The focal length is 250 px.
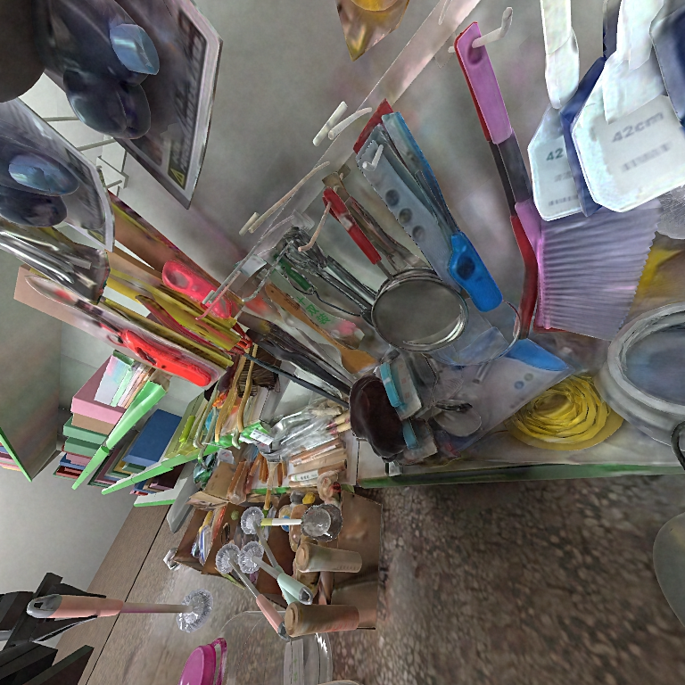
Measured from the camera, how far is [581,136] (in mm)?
190

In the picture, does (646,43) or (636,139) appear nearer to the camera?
(646,43)

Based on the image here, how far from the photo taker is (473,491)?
2.185 ft

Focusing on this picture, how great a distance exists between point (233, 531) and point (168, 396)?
73.6cm

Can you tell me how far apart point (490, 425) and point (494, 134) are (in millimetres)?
460

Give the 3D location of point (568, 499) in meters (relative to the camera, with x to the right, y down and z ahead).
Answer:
(0.491, 0.340, 0.533)

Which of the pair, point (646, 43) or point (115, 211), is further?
point (115, 211)

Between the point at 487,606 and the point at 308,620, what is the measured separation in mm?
390

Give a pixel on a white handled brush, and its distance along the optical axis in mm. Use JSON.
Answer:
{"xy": [638, 169], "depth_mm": 186}

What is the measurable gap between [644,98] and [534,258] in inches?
8.56

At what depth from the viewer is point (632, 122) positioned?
0.177 metres

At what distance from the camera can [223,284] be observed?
30.2 centimetres

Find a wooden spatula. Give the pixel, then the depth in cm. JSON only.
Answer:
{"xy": [295, 317], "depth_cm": 58.1}

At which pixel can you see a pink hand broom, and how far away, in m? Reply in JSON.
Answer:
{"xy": [605, 285], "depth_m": 0.326}

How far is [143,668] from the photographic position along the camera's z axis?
1.342 metres

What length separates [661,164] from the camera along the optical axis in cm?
18.0

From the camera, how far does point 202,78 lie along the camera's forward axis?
0.495ft

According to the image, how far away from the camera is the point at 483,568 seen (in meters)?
0.572

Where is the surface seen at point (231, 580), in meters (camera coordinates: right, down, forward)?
(-0.421, 0.901, 0.930)

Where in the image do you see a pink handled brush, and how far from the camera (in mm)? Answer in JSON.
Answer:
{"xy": [66, 606], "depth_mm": 411}
